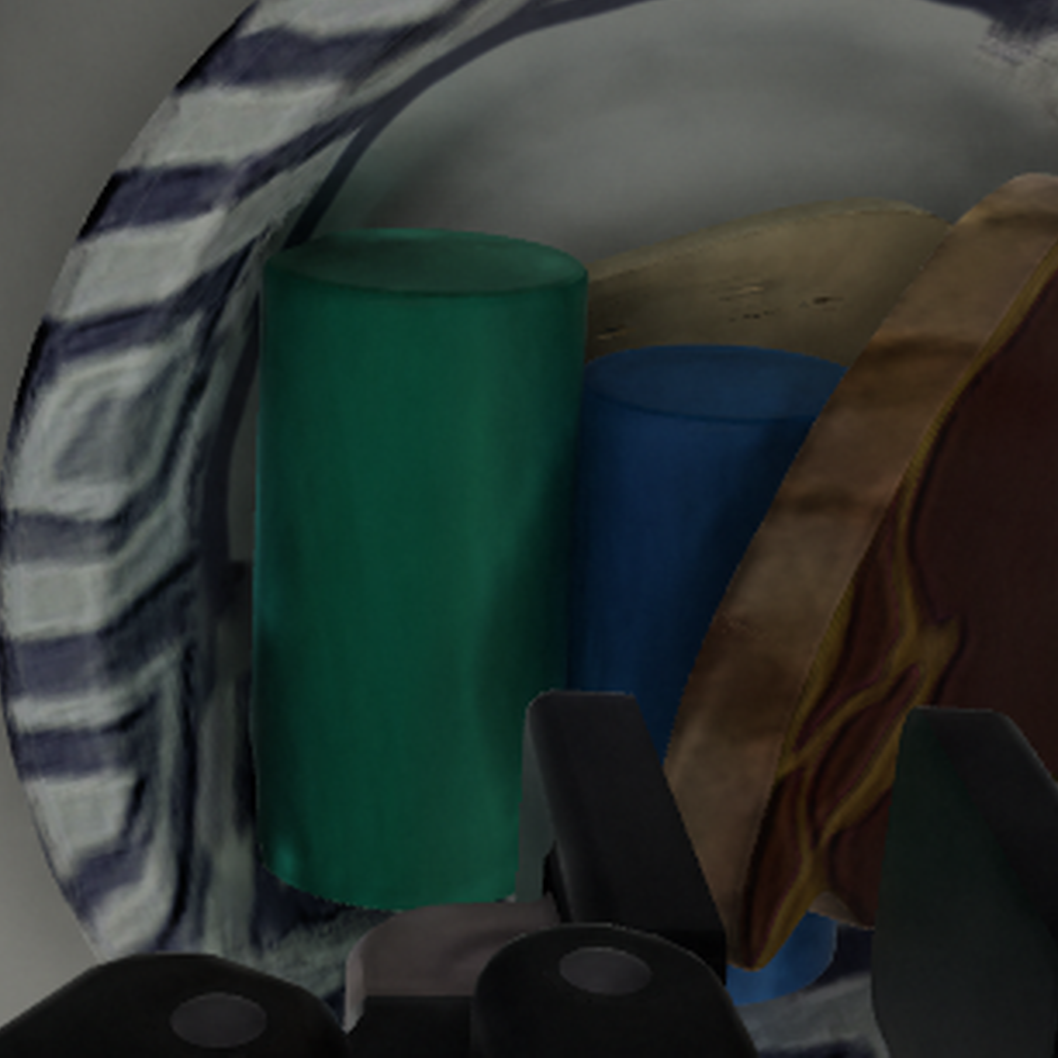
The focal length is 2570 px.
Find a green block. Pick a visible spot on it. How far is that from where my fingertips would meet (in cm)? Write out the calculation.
Where the fingertips would meet: pixel (747, 837), depth ≈ 16.8 cm
Green block: pixel (409, 758), depth ≈ 23.8 cm
Ahead = object depth − fingertip depth = 23.8 − 16.8 = 7.0 cm
Right of the fingertips ≈ -1.8 cm
Down from the fingertips ≈ 0.4 cm
Distance = √(ahead² + right² + down²) = √(7.0² + (-1.8)² + 0.4²) = 7.2 cm
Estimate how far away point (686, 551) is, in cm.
23.9
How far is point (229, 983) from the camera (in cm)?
11.8
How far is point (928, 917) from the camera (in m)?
0.157
